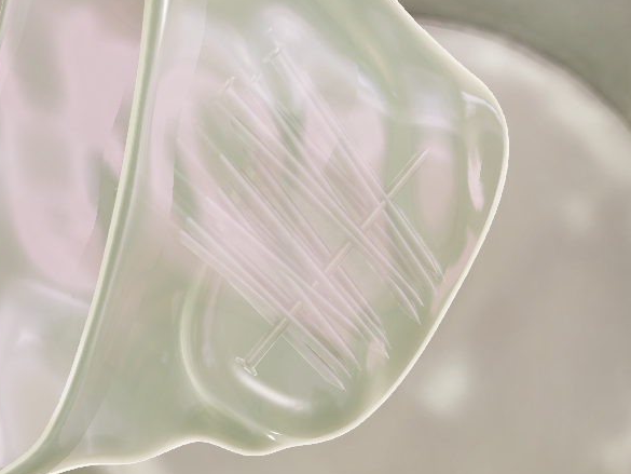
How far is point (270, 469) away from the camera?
21.5cm

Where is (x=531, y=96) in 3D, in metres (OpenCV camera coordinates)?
(0.058, -0.037, 0.238)

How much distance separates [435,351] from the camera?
223 mm

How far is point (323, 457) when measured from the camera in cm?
21.6

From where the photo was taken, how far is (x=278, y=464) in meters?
0.215

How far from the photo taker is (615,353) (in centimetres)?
22.4

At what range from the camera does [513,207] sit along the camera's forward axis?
0.760ft

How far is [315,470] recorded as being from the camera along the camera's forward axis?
21.5 centimetres

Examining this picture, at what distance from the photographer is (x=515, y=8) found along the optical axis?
23.6 centimetres

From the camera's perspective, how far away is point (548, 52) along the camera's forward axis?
0.785ft
